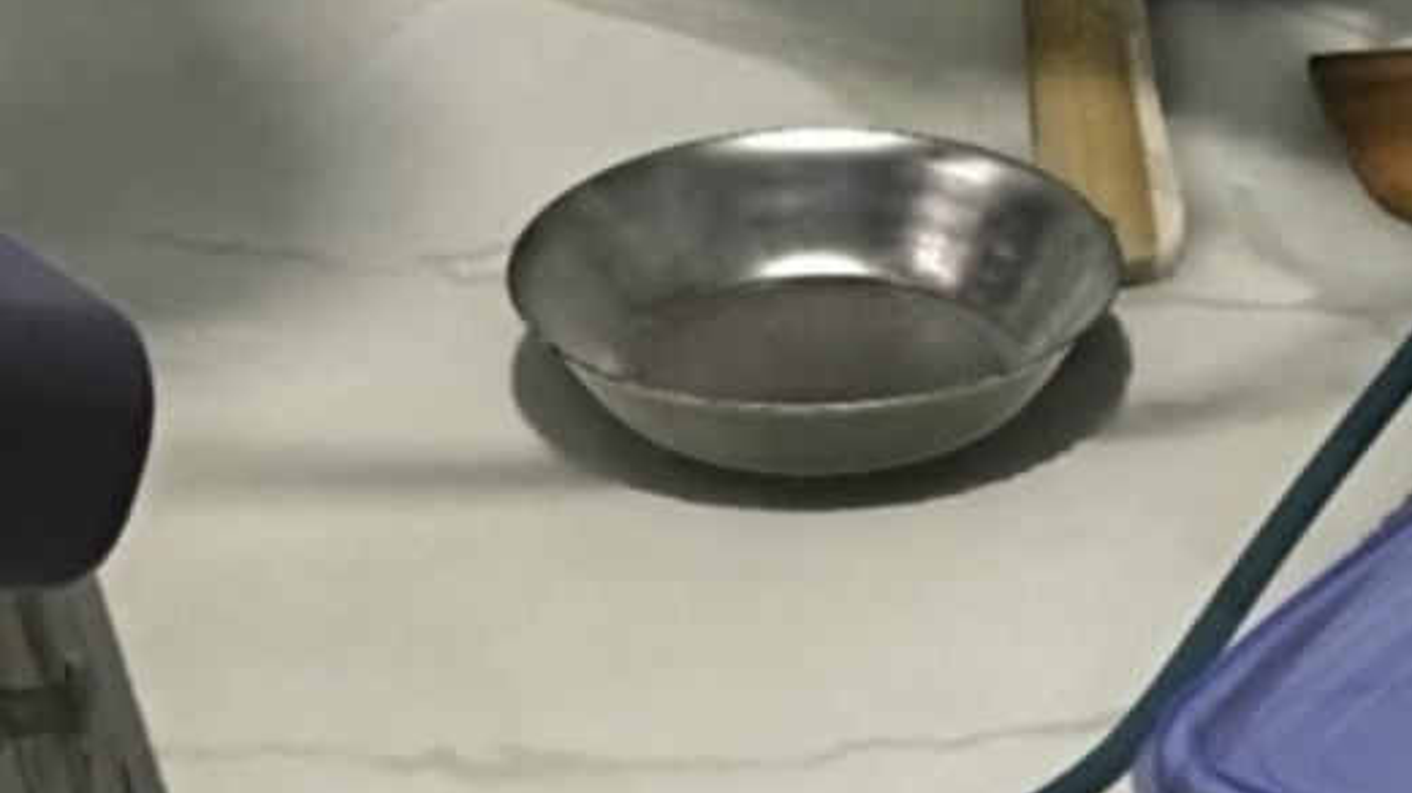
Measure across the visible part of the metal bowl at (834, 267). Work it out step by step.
Actual span ≈ 13.0 cm
Opposite edges: (510, 301), (1112, 301)
Apparent span = 1112 - 510 = 602 px
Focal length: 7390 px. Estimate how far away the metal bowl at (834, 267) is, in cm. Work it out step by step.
Depth = focal length × actual span / apparent span = 7390 × 13.0 / 602 = 159.6 cm
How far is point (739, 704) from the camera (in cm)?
148.4
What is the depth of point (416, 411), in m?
1.60
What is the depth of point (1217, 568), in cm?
153.0
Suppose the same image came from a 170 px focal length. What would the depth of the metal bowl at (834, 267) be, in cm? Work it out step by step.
Depth = focal length × actual span / apparent span = 170 × 13.0 / 602 = 3.7 cm
